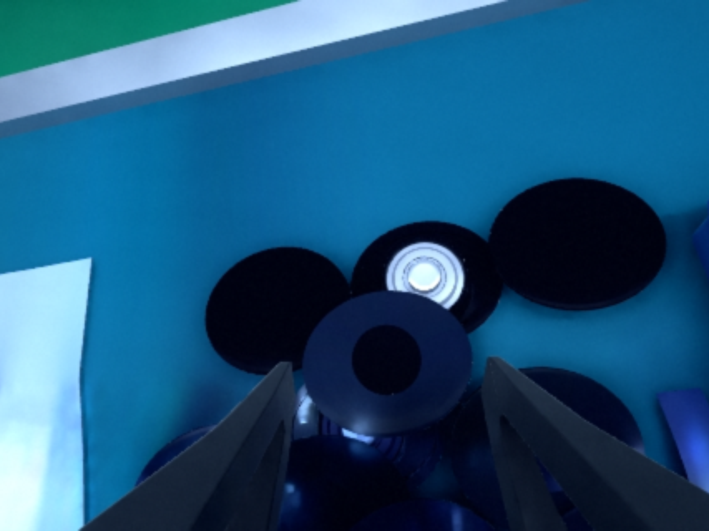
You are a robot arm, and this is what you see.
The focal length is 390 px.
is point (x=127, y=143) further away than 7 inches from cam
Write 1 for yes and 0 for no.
1
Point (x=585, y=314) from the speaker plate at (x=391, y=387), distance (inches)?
4.1
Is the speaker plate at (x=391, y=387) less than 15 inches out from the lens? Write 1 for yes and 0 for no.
1
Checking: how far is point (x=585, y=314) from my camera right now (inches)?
7.6
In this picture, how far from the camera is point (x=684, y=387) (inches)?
6.9
